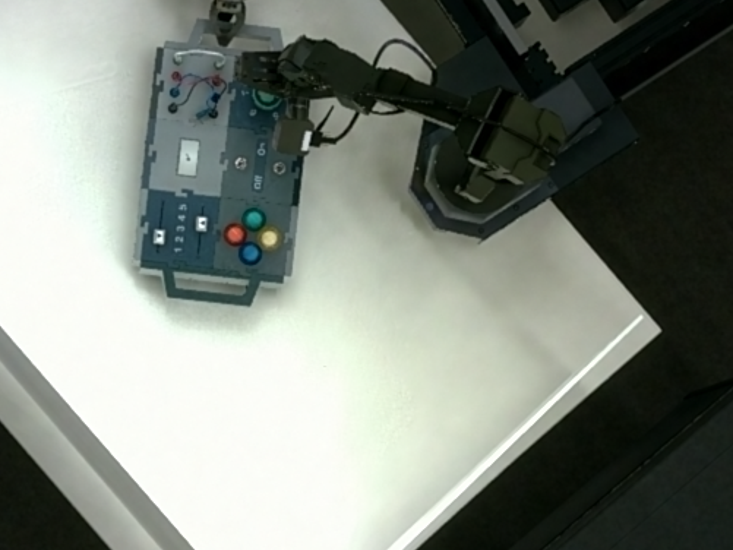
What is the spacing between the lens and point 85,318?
175.99 inches

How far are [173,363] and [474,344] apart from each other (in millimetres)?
429

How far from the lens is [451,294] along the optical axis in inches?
178.14

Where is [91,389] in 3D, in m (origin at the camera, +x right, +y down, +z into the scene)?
(-0.385, 0.161, 4.460)

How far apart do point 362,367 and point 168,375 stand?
0.273 metres

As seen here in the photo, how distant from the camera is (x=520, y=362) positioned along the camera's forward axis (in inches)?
178.12

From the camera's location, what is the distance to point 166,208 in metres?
4.410

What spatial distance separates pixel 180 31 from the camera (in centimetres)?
452.6

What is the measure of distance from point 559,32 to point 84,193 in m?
0.737

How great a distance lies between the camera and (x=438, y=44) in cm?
484.3

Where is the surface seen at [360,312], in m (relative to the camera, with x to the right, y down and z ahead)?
(-0.008, 0.053, 4.509)

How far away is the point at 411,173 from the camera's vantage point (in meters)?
4.537

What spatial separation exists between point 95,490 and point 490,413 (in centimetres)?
56.8

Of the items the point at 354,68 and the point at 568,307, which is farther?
the point at 568,307

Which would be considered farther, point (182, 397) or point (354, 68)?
point (182, 397)

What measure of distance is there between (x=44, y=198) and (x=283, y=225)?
0.344 m

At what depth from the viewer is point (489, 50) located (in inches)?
175.50

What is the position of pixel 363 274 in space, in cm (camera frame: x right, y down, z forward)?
(-0.4, -0.1, 451.5)

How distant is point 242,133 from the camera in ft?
14.541

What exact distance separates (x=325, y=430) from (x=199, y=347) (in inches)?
8.37

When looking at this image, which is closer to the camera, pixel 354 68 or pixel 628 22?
pixel 354 68
